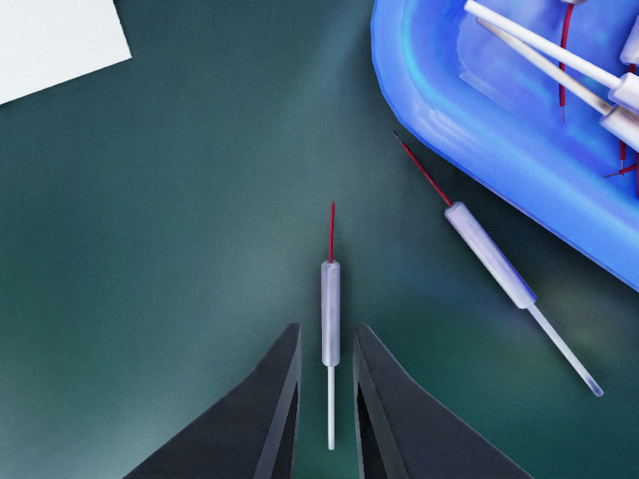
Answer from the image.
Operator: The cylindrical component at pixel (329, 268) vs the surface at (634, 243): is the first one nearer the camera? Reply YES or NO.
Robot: NO
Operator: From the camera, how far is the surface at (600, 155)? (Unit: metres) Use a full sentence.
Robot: Measured from the camera, the surface at (600, 155) is 0.106 metres away.
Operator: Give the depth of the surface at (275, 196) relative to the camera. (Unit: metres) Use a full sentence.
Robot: Looking through the camera, the surface at (275, 196) is about 0.132 metres away.
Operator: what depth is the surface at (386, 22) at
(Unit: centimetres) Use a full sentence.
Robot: Along the camera's viewing axis, the surface at (386, 22) is 8.5 centimetres out.
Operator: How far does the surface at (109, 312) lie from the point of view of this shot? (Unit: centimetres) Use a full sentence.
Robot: In camera coordinates, the surface at (109, 312) has a depth of 16.2 centimetres.
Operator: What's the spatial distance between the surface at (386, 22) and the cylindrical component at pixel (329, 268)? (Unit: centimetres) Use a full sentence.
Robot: The actual distance between the surface at (386, 22) and the cylindrical component at pixel (329, 268) is close to 6.9 centimetres.
